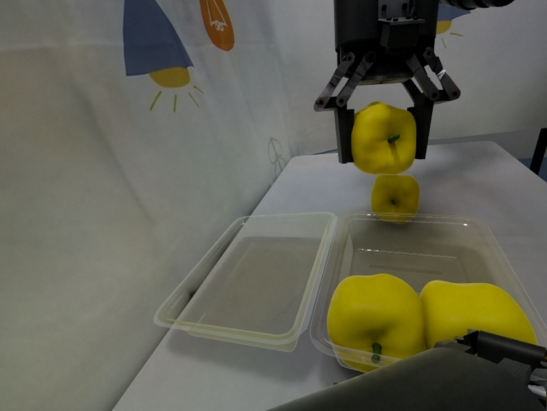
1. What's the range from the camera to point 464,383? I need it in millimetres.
That's 62 millimetres.
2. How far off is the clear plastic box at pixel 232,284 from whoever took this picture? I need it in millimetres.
The clear plastic box at pixel 232,284 sits about 351 millimetres away.
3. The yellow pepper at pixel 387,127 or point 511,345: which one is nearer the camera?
Pretty sure it's point 511,345.
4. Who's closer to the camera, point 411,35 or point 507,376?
Point 507,376 sits closer.
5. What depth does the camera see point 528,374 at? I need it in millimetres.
83 millimetres from the camera.
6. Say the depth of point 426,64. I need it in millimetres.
Roughly 245 millimetres.
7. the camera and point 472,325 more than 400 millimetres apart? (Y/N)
N
